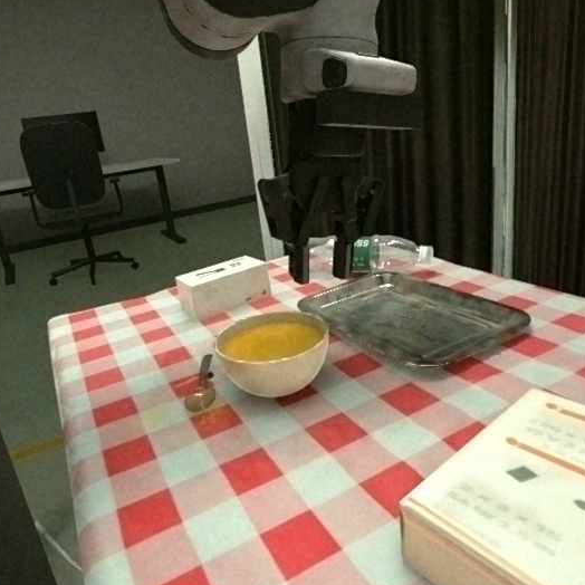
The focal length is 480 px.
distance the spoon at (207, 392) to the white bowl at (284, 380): 3.8 inches
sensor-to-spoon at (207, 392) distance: 19.4 inches
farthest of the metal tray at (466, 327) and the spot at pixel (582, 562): the metal tray at (466, 327)
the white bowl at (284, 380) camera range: 17.4 inches
